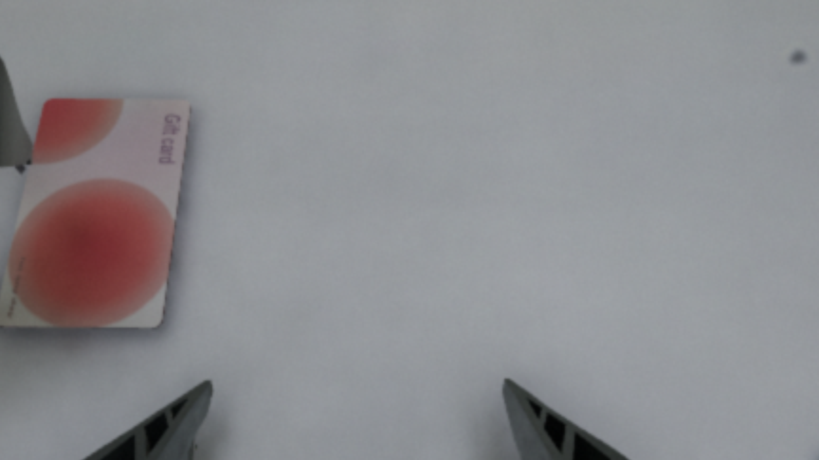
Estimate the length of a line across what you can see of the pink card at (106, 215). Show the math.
Real size ≈ 5.5 cm
Opposite edges: (21, 204), (176, 224)
Apparent size = √((176 - 21)² + (224 - 204)²) = 156 px
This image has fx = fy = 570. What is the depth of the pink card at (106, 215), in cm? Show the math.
Depth = focal length · real size / apparent size = 570 · 5.5 / 156 = 20.1 cm
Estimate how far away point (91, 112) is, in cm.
20.9
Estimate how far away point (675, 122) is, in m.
0.212
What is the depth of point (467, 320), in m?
0.188
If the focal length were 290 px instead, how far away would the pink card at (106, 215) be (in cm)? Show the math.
Depth = focal length · real size / apparent size = 290 · 5.5 / 156 = 10.2 cm
